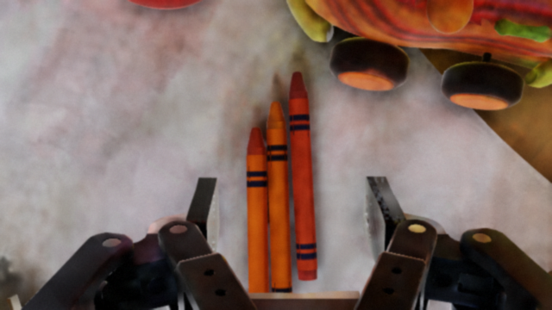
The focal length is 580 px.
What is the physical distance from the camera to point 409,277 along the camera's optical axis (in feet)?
0.457

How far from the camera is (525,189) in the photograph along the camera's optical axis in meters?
0.229

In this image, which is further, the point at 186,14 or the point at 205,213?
the point at 186,14

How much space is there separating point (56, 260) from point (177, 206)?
52mm

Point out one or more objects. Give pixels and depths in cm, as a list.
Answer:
- orange crayon (283, 248): 22.1 cm
- red crayon (304, 219): 22.1 cm

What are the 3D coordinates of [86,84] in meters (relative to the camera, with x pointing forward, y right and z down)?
(0.229, -0.075, -0.028)

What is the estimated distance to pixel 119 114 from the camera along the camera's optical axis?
0.756ft

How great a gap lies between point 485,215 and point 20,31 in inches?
7.51

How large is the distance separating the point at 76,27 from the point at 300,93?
90 mm

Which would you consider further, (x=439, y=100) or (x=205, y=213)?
(x=439, y=100)

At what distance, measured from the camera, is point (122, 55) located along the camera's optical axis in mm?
231

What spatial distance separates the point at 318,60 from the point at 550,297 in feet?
0.418

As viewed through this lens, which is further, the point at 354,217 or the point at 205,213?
the point at 354,217

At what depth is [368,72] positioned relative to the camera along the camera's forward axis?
0.678ft

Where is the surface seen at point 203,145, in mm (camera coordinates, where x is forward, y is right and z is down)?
(230, -29, -4)

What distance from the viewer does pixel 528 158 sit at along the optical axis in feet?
0.766

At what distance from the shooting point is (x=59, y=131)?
9.00 inches

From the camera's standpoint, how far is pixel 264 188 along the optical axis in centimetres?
22.3
